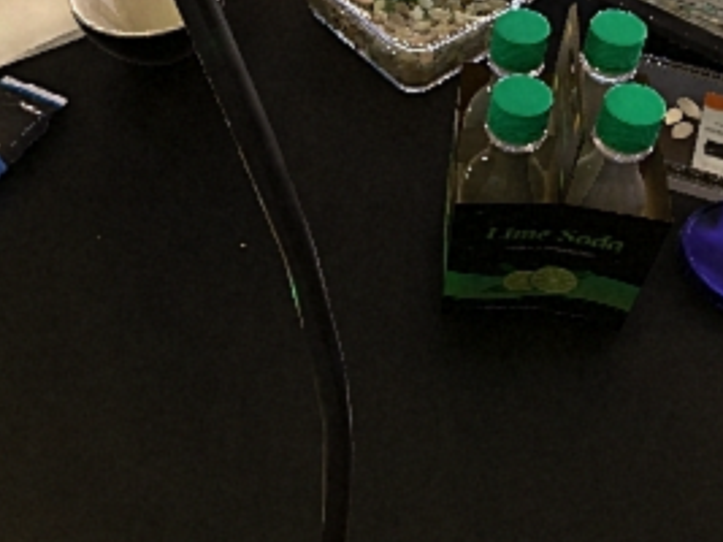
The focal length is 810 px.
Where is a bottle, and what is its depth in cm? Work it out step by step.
Location: (507, 174)
Endpoints: (469, 162), (538, 162)
Span in the image = 538 − 469 = 69 px
Actual span ≈ 3.7 cm
Depth = focal length × actual span / span in the image = 810 × 3.7 / 69 = 43.4 cm
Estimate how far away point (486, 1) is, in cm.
64.0
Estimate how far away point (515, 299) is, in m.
0.487
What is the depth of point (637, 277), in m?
0.450
